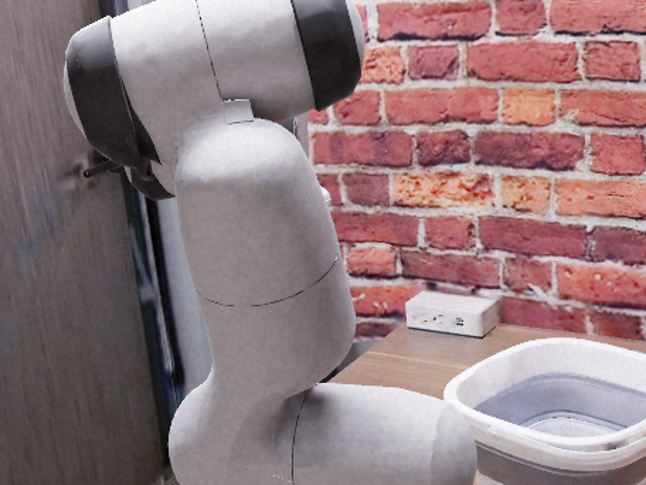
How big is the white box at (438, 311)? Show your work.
True span ~ 15.6 cm
Edges: (405, 308), (499, 319)
Span in pixels = sqrt((499 - 405)**2 + (319 - 308)**2) = 95 px
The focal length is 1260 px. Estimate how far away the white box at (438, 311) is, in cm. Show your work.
Depth = focal length * true span / span in pixels = 1260 * 15.6 / 95 = 206.9 cm
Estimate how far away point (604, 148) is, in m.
1.901
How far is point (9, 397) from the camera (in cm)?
300.1
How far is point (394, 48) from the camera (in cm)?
203.3
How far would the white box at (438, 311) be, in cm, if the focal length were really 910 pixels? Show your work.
Depth = focal length * true span / span in pixels = 910 * 15.6 / 95 = 149.4 cm
